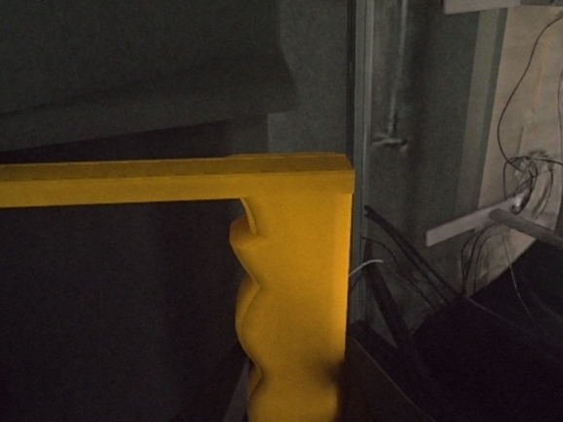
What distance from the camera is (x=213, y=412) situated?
0.076 meters

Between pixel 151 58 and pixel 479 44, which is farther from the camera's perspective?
pixel 479 44

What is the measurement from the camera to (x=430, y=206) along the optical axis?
1.634 metres

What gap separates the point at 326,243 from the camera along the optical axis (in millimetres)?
86

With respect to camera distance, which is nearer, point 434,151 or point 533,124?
point 434,151

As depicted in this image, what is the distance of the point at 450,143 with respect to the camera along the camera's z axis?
157.0cm

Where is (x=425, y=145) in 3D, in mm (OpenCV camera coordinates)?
(458, -209, 1514)

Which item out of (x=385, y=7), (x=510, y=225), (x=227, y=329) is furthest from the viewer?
(x=510, y=225)

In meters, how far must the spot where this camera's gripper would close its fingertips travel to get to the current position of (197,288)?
0.035

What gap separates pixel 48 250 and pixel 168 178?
46 mm

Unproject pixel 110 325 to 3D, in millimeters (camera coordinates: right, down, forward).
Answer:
(-42, 29, 123)

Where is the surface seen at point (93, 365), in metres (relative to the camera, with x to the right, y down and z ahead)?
(-0.047, 0.039, 0.124)

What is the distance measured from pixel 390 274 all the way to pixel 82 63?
1639mm

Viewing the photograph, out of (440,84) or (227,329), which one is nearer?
(227,329)

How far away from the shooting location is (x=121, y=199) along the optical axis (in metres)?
0.080

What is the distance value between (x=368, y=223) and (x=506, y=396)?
0.704 metres

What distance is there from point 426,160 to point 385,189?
18.0cm

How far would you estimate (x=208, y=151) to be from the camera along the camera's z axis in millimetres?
119

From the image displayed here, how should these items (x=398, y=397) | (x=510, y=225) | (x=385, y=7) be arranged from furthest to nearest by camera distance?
(x=510, y=225), (x=385, y=7), (x=398, y=397)

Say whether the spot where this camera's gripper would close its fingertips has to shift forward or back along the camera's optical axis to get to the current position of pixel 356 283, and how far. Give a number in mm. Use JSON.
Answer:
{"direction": "forward", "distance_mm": 1395}

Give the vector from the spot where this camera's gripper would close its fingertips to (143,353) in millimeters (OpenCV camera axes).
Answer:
(-40, 3, 17)

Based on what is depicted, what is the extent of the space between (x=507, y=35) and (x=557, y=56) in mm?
319

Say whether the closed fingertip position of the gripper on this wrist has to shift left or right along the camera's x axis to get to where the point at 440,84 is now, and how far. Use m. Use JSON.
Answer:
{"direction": "right", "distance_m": 0.481}

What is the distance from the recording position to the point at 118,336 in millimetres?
125

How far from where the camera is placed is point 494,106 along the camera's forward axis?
162.6 cm

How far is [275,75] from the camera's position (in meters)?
0.107

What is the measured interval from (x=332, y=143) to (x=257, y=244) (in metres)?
1.261
